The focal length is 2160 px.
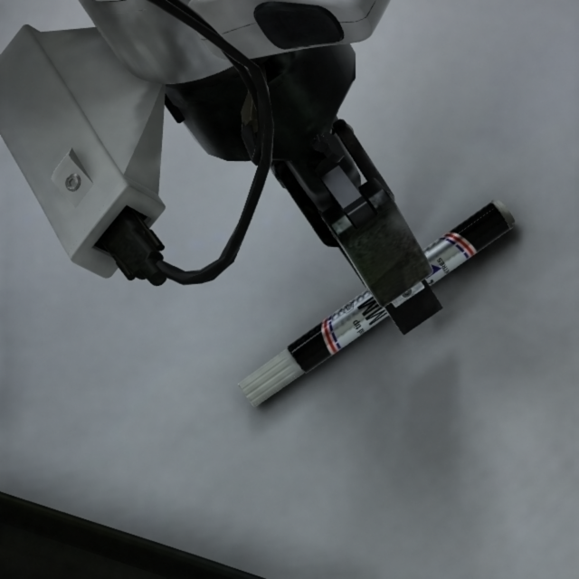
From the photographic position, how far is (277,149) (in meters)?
0.861

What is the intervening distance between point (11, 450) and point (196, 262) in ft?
0.421

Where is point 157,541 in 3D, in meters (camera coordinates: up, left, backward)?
(-0.111, 0.058, -0.957)

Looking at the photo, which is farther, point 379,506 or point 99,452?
point 99,452

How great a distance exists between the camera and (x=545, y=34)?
1.055 metres

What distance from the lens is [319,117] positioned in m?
0.859

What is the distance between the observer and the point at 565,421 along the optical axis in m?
0.898

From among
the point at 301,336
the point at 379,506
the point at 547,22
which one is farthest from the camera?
the point at 547,22

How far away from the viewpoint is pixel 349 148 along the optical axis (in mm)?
894

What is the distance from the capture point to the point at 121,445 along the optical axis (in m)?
1.006

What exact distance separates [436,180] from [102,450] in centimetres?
20.2

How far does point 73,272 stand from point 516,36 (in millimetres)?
252

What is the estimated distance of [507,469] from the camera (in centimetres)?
89.5

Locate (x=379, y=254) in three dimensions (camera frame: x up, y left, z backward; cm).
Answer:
(1.4, -3.6, -87.0)

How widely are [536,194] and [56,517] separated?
26.1cm

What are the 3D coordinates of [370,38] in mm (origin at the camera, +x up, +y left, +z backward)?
(129, -42, -1113)

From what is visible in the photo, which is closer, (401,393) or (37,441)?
(401,393)

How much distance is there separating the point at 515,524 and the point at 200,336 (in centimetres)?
21.6

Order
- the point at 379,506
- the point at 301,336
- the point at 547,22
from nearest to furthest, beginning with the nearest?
1. the point at 379,506
2. the point at 301,336
3. the point at 547,22

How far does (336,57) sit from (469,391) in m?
0.165

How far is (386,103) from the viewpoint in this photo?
1.075 meters

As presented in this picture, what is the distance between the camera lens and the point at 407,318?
0.942 metres
